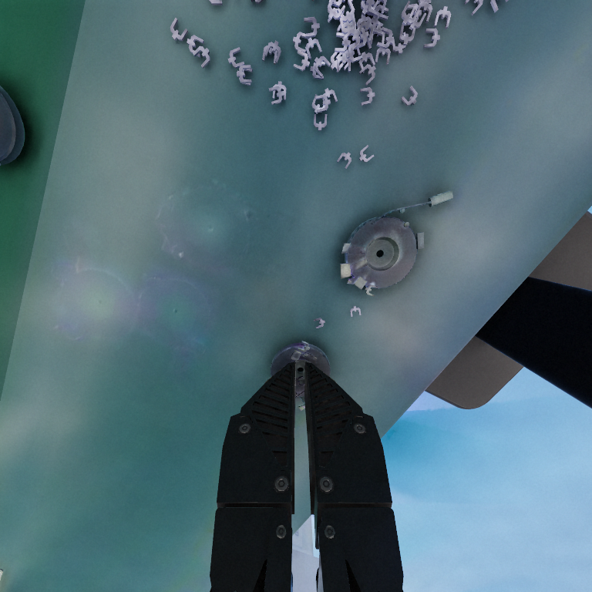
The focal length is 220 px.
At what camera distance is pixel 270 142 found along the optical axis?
0.390ft

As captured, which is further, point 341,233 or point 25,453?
point 25,453

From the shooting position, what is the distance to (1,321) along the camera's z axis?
152 millimetres

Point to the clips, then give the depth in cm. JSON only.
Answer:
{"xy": [361, 25], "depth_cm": 10.1}

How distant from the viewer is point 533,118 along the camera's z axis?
0.116m

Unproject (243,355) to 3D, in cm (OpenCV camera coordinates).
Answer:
(-3.8, 4.3, 15.9)

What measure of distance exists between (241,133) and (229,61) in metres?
0.030

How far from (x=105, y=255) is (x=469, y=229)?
222 mm

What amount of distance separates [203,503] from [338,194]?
0.286 meters

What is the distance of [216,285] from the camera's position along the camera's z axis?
143 millimetres

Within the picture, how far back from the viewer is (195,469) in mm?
193

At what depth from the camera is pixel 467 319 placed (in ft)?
0.494

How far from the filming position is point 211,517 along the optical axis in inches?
8.37

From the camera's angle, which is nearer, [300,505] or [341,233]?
[341,233]

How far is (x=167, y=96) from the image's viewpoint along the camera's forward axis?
0.113 metres

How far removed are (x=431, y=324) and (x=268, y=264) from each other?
4.62 inches

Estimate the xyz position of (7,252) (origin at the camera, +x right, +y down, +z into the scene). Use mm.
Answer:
(-180, -27, 138)

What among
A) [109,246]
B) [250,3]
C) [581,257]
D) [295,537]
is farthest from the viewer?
[295,537]
